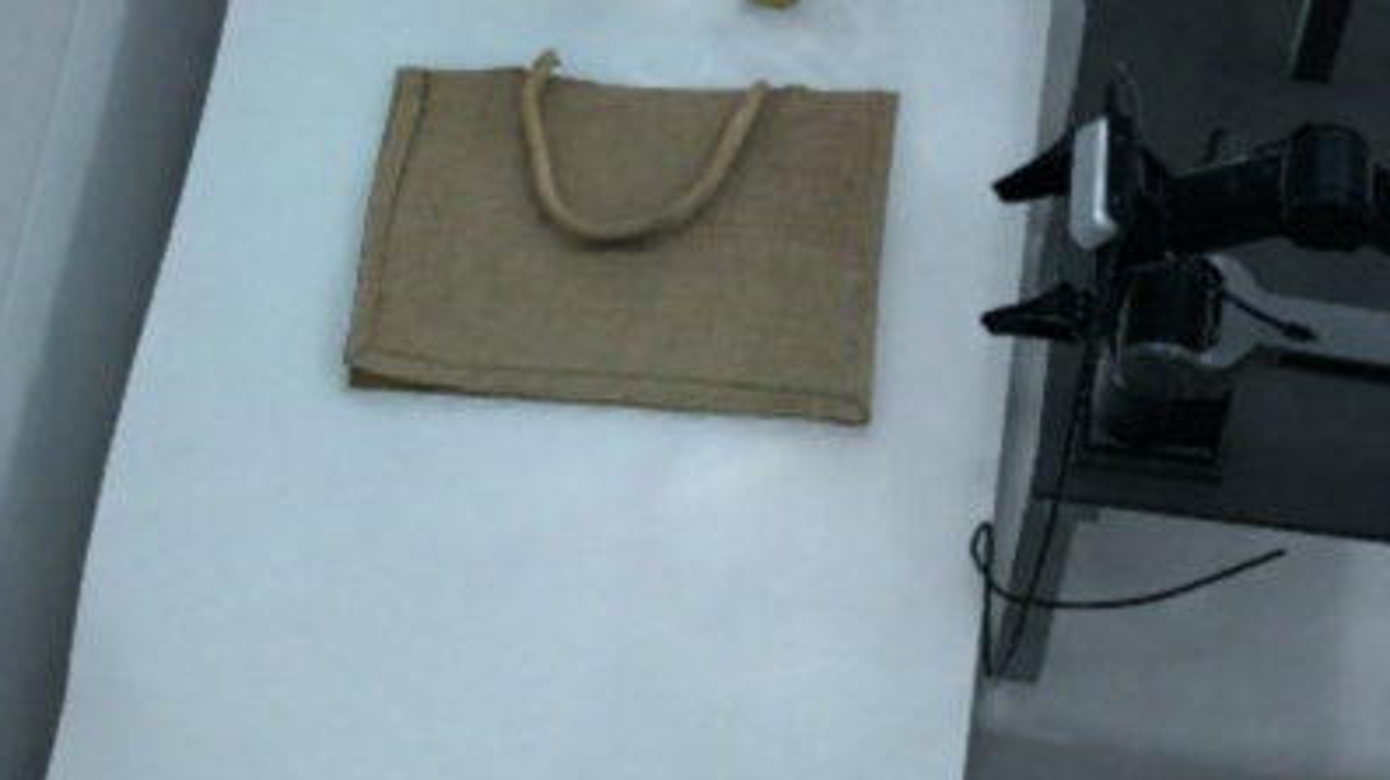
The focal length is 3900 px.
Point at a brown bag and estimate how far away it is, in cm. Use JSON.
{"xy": [698, 302], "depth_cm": 293.4}
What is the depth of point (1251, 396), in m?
2.812
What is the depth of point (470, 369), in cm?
291.5
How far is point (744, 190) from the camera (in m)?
2.979
